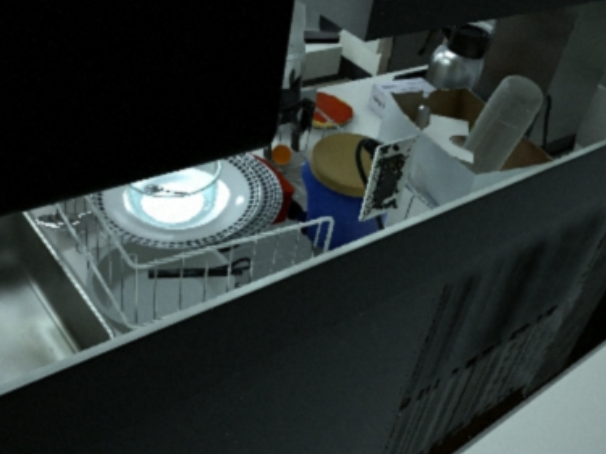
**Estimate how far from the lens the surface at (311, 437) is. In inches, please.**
The depth is 49.2 inches.

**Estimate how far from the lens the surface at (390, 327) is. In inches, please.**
The depth is 47.1 inches.

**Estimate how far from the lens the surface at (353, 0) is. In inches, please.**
The depth is 28.8 inches.

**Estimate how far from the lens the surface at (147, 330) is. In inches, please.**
The depth is 31.5 inches.

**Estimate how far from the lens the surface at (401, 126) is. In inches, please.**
The depth is 55.4 inches.

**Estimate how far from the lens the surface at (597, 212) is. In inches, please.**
The depth is 62.5 inches.

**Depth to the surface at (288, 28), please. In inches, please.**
26.2 inches or so.

